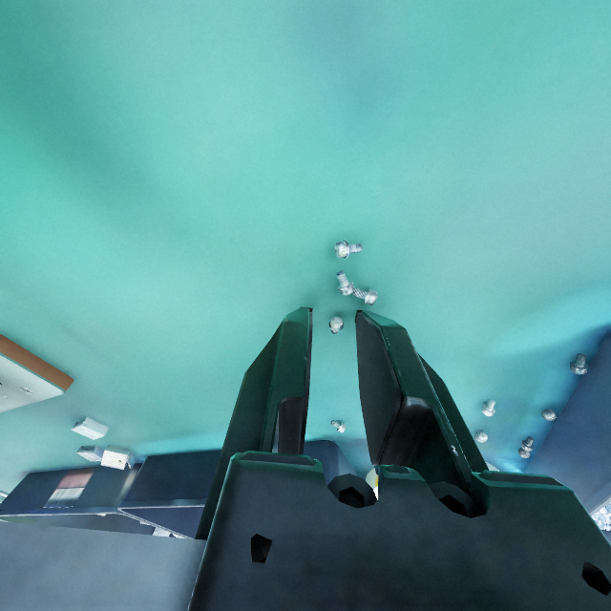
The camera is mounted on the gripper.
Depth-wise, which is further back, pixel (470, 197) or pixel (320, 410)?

Pixel (320, 410) is deeper.

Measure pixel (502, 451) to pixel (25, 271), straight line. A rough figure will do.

~26cm

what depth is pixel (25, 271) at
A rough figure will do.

It's 11cm away.

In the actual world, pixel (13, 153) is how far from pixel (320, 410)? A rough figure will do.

~16cm

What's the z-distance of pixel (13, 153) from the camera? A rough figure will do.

Depth: 8cm.

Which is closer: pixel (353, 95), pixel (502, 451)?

Pixel (353, 95) is the nearer one.

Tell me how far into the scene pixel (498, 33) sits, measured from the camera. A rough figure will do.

Roughly 6cm.

